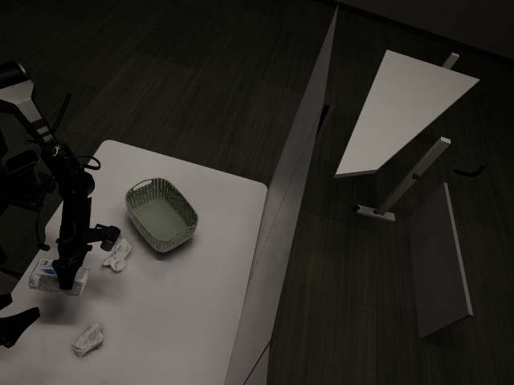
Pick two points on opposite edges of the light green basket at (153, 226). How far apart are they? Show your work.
True size ≈ 16.2 cm
Opposite edges: (137, 229), (183, 196)
Apparent size = sqrt((183 - 137)^2 + (229 - 196)^2) = 57 px
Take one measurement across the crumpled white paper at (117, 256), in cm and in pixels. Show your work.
True size ≈ 8.1 cm
Opposite edges: (111, 266), (127, 241)
Apparent size = sqrt((127 - 111)^2 + (266 - 241)^2) = 30 px
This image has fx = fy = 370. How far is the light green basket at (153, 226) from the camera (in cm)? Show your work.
Distance = focal length * true size / apparent size = 370 * 16.2 / 57 = 105.2 cm
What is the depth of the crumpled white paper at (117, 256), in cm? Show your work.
Distance = focal length * true size / apparent size = 370 * 8.1 / 30 = 99.9 cm
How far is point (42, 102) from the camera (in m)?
2.36
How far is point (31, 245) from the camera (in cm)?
177.3
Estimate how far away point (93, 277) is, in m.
0.99
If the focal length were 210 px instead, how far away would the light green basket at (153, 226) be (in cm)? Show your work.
Distance = focal length * true size / apparent size = 210 * 16.2 / 57 = 59.7 cm
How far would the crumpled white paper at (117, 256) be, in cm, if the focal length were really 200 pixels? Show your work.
Distance = focal length * true size / apparent size = 200 * 8.1 / 30 = 54.0 cm
